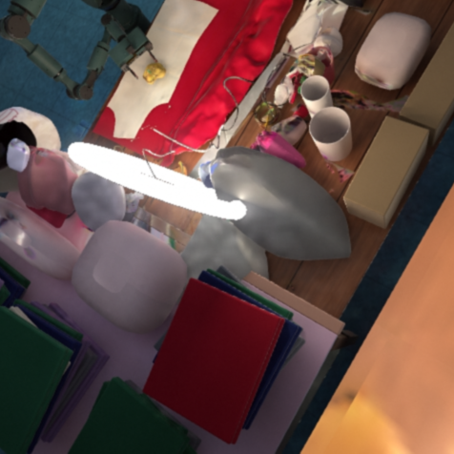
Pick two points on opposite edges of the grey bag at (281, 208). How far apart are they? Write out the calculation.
Actual span ≈ 48.6 cm
Opposite edges: (213, 159), (348, 257)
Span in pixels = √((348 − 213)² + (257 − 159)²) = 167 px
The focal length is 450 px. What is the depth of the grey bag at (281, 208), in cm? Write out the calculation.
Depth = focal length × actual span / span in pixels = 450 × 48.6 / 167 = 131.0 cm
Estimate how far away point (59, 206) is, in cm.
142.7
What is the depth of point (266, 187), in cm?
128.2
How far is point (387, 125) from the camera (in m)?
1.225
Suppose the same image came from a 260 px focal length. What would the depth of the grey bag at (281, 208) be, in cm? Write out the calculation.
Depth = focal length × actual span / span in pixels = 260 × 48.6 / 167 = 75.7 cm
